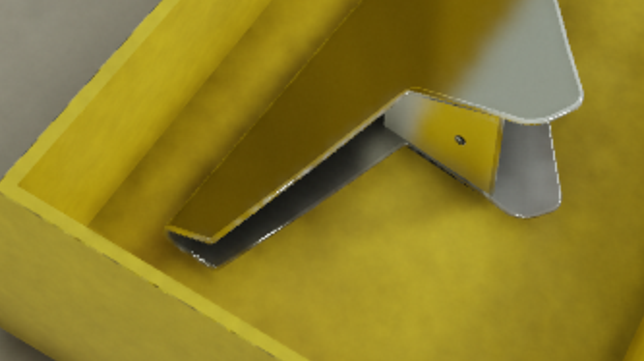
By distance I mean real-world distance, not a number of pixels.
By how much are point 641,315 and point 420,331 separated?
5.8cm

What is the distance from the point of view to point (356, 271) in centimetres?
31.8

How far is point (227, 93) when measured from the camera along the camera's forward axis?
336 millimetres

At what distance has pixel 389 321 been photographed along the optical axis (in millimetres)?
313

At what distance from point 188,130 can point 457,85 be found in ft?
0.217

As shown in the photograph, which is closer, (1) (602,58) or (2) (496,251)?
(2) (496,251)

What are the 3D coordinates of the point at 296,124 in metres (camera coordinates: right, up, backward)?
(-0.006, 0.013, -0.322)

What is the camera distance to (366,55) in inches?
13.18

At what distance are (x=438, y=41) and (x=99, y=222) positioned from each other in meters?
0.093

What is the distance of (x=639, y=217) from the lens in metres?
0.342

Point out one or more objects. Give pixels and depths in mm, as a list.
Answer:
- metal bracket [488,93]: 314 mm

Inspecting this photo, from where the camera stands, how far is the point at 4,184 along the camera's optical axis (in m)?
0.249

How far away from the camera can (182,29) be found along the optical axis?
0.292 meters

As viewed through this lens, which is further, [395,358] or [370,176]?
[370,176]

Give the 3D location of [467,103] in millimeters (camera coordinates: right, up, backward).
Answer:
(34, 18, -314)

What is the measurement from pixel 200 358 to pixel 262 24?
118mm

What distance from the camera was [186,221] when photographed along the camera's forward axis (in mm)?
306
